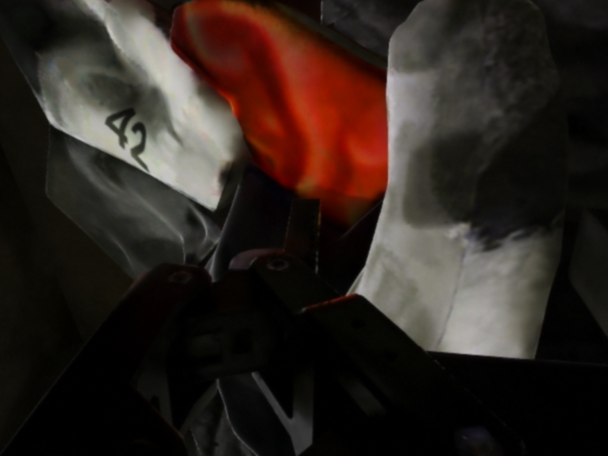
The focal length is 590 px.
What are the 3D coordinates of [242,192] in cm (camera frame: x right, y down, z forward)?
(-2.8, -1.6, 27.2)

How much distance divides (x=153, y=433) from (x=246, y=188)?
0.20 meters

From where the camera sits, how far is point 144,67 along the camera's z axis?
0.28 meters

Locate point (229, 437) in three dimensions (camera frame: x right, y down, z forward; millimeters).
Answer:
(-57, 160, 452)

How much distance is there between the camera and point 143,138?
284 millimetres

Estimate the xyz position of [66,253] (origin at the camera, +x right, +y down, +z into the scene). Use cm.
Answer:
(-21.1, 2.3, 52.7)

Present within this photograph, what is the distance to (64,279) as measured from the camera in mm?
552

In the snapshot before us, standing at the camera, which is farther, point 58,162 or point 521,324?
point 58,162

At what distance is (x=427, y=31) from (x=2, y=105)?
1.286 ft

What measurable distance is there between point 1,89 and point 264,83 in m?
0.29

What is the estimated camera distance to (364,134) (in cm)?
23.6

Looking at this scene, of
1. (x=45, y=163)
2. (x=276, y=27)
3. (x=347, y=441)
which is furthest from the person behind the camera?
(x=45, y=163)

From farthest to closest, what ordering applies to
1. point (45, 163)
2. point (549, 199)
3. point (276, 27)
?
point (45, 163)
point (276, 27)
point (549, 199)

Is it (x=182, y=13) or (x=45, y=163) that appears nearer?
(x=182, y=13)

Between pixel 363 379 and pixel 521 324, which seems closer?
pixel 363 379

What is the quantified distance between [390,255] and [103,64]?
19.1 centimetres

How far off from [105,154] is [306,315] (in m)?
0.25

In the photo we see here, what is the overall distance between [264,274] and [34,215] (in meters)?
0.46

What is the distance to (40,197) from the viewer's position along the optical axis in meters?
0.49

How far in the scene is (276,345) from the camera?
0.386 feet

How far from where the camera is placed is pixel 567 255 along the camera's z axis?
238mm

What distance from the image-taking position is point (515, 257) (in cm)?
15.5

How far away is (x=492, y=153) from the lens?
5.85 inches
